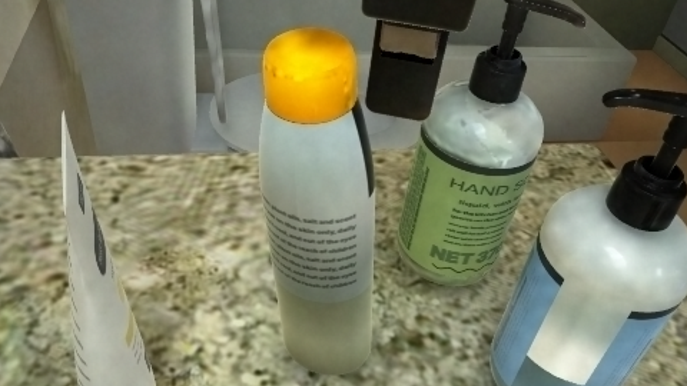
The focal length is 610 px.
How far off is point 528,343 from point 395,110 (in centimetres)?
15.9

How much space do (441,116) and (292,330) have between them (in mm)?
138

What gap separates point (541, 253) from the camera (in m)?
0.278

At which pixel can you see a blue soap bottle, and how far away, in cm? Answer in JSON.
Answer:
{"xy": [590, 323], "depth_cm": 26.6}

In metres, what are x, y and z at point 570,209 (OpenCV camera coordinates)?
(0.101, 0.007, 0.271)

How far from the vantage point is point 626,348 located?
271mm

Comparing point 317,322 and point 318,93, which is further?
point 317,322

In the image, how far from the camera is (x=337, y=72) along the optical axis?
205 millimetres

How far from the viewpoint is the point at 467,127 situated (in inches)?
12.50

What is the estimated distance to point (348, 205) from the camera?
0.789ft

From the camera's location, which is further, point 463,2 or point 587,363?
point 587,363

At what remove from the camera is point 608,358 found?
276 mm

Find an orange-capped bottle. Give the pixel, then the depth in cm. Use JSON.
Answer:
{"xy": [325, 265], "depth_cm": 26.3}

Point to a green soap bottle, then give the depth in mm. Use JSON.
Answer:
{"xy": [467, 219], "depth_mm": 346}

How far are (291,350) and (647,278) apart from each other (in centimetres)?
18.1

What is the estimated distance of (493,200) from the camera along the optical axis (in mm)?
338

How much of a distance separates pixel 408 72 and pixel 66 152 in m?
0.115

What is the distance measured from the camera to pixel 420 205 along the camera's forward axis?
36.0 cm

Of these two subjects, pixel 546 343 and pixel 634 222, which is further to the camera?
pixel 546 343

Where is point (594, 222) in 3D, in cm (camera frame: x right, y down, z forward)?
(10.8, 1.3, 26.0)
